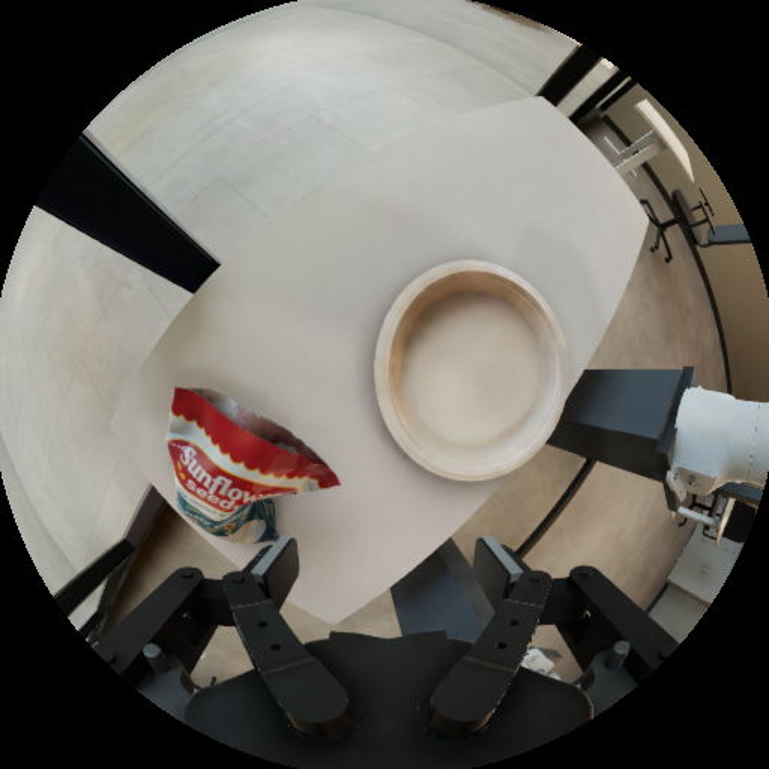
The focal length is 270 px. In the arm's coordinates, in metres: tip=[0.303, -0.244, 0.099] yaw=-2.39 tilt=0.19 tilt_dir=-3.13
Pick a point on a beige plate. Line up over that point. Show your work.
Beige plate: pixel (499, 365)
Spot straight below the gripper: (364, 464)
Error right in the image ≈ 0.140 m
Error up in the image ≈ 0.097 m
Image right, in the arm's axes = (cos(yaw), sin(yaw)) = (cos(-2.39), sin(-2.39)) = (-0.731, -0.683)
Image up, in the arm's axes = (-sin(yaw), cos(yaw)) = (0.683, -0.731)
Move = error right × image right + error up × image up = 0.140 × (-0.731, -0.683) + 0.097 × (0.683, -0.731) = (-0.036, -0.167) m
New position = tip + move = (0.303, -0.244) + (-0.036, -0.167) = (0.267, -0.411) m
Length of the move = √((-0.036)² + (-0.167)²) = 0.171 m
Lined up to begin with (within 0.02 m)? 0.171 ≥ 0.02, so no
